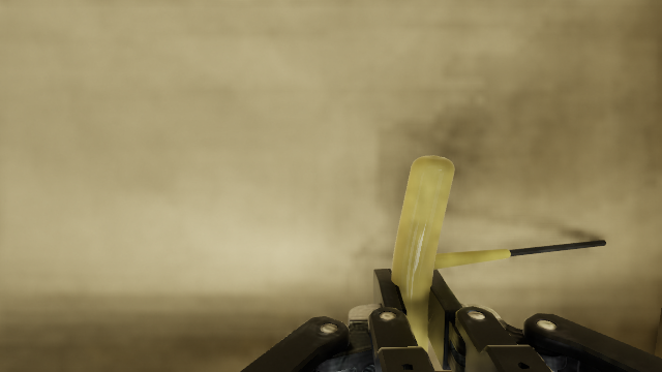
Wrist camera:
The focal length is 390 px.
Estimate the distance from the camera to the point at (329,212).
Answer: It's 18.1 cm away.
What's farther from the viewpoint: the yellow hex key at (423,178) or the point at (76,16)?
Answer: I think the point at (76,16).
I'd like the distance from the camera to the point at (541,5).
Answer: I'd estimate 16.5 cm.
